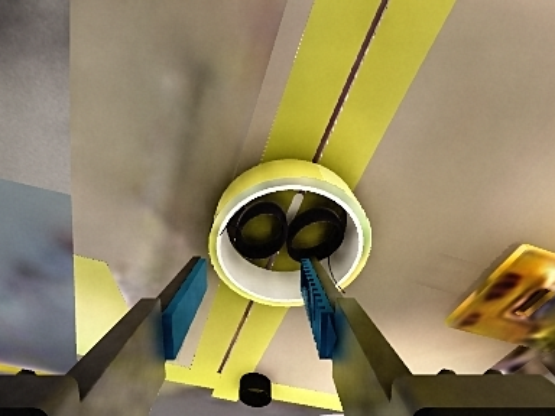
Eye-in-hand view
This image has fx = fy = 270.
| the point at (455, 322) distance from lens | 20.3 centimeters |
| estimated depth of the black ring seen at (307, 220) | 15.0 centimeters |
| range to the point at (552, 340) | 21.7 centimeters |
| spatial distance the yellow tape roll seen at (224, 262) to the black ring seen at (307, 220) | 5.2 centimeters |
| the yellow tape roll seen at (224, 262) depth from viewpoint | 14.8 centimeters |
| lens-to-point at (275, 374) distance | 24.4 centimeters |
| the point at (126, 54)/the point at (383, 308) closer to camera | The point at (126, 54) |
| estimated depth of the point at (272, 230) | 16.5 centimeters |
